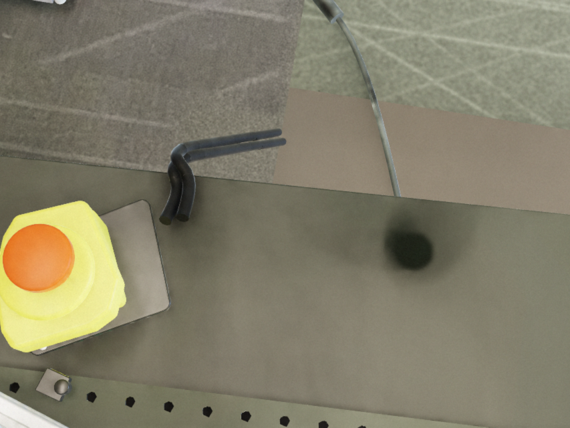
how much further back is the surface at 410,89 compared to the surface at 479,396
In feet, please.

Roughly 3 ft.

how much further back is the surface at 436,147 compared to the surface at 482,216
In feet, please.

Roughly 3 ft.

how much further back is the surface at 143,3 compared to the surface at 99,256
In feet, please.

Roughly 3 ft.

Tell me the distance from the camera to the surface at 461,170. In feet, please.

Roughly 4 ft.

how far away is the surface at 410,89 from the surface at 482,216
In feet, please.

I get 3 ft.

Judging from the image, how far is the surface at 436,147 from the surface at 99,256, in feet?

roughly 3 ft

